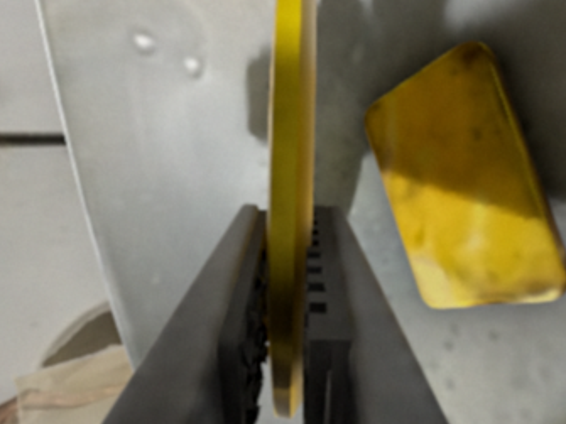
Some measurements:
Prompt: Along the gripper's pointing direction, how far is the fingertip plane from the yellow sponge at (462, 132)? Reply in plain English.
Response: Estimated 7.7 centimetres.

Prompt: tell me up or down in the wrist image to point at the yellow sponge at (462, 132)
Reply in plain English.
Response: The gripper should go up.

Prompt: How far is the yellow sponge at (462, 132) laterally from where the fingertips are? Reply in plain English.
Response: 6.5 centimetres right to line up with the yellow sponge at (462, 132).

